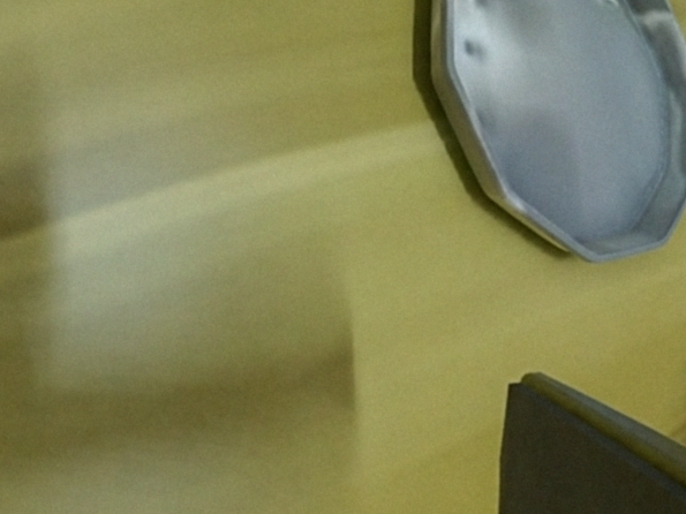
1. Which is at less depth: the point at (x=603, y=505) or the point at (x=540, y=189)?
point at (x=603, y=505)
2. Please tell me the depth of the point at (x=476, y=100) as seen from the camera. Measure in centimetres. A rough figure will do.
16
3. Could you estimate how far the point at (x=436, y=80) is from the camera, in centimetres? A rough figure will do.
16
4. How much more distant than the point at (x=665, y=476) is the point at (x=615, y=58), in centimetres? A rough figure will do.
14
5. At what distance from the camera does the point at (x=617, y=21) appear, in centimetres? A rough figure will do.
19
